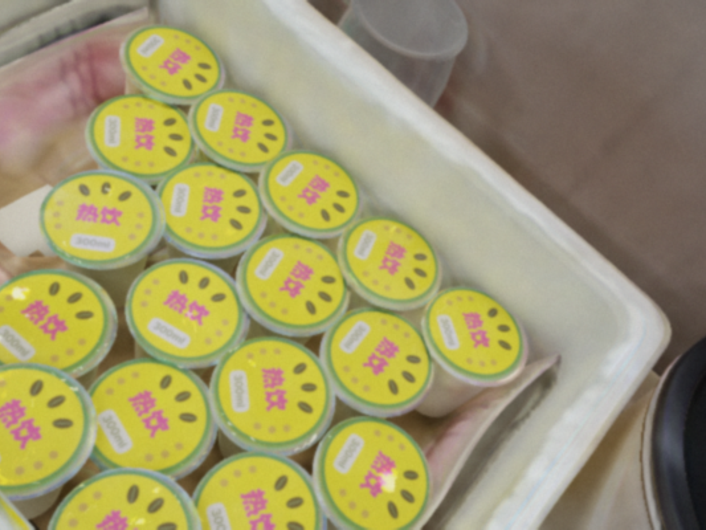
the spot at 73,45 or the spot at 70,366 in front:
the spot at 70,366
the sealed cup at 355,355 depth estimate:
60 centimetres
estimated depth of the spot at 44,298:
55 centimetres
the sealed cup at 355,355 to the spot at 70,366 dist:
21 centimetres
the spot at 213,198 depth beyond the spot at 39,406:
13 centimetres
the spot at 205,174 ↔ the spot at 73,45 distance:
18 centimetres
d(the spot at 213,198, the spot at 39,406):
22 centimetres
